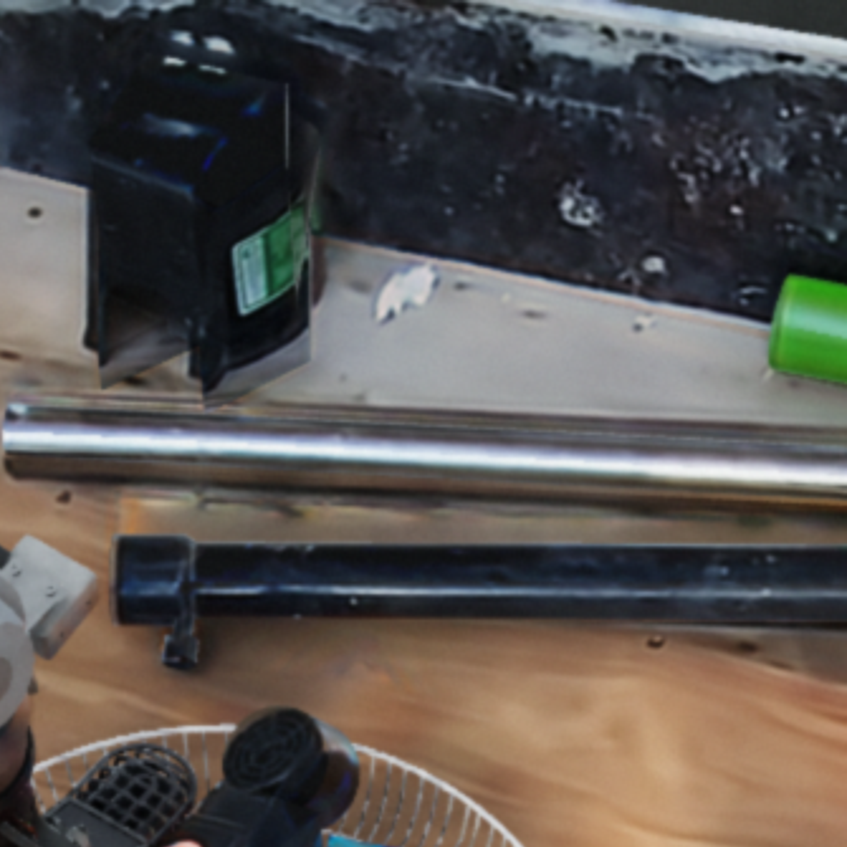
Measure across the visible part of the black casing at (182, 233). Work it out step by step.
True size ~ 11.8 cm
Opposite edges: (98, 229), (310, 240)
Size in the image = sqrt((310 - 98)**2 + (240 - 229)**2) = 212 px
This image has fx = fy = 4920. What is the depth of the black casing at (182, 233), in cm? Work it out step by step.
Distance from the camera = focal length * true size / size in the image = 4920 * 11.8 / 212 = 273.8 cm
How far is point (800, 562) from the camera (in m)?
2.55
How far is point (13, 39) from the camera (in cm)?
283.7
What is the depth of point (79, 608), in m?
2.21
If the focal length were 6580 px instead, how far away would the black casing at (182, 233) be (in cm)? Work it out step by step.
Distance from the camera = focal length * true size / size in the image = 6580 * 11.8 / 212 = 366.2 cm
